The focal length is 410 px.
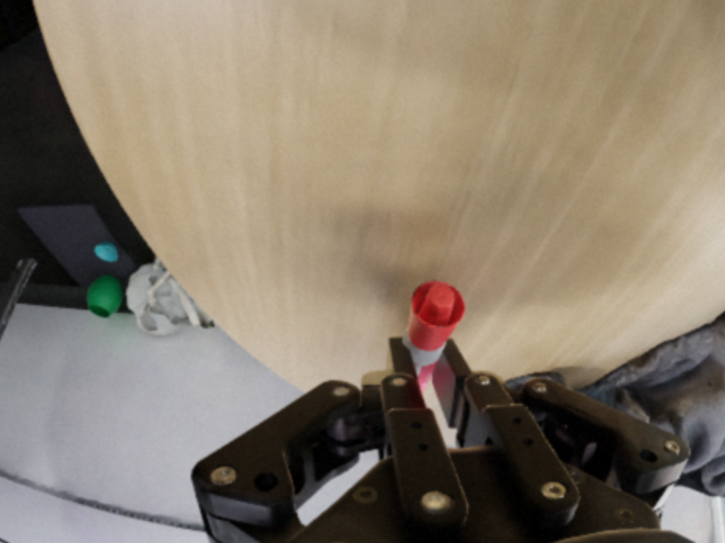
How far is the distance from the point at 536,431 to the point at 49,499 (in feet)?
5.267

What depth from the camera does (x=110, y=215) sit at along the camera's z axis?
116.0 cm

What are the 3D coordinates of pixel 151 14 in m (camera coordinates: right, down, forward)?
(-0.048, -0.060, 0.072)

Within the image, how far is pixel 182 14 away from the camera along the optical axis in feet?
0.242

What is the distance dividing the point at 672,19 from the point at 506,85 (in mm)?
49

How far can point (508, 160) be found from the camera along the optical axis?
0.108 m

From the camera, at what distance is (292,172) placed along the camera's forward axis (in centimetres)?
11.4

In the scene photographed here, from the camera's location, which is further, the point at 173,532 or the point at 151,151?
the point at 173,532

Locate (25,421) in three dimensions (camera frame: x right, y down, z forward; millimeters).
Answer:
(-1309, 564, 1120)

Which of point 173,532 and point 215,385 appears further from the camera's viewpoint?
point 215,385

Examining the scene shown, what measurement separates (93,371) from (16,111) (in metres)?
0.978

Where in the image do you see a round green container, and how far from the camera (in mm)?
(107, 290), 1348 mm

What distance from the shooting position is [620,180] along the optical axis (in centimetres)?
10.9

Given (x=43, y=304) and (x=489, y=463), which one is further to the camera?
(x=43, y=304)

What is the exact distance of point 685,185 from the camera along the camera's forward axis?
107 millimetres

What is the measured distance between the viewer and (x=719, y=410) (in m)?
0.157

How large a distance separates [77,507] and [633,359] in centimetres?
154.1

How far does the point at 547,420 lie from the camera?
12.4 centimetres
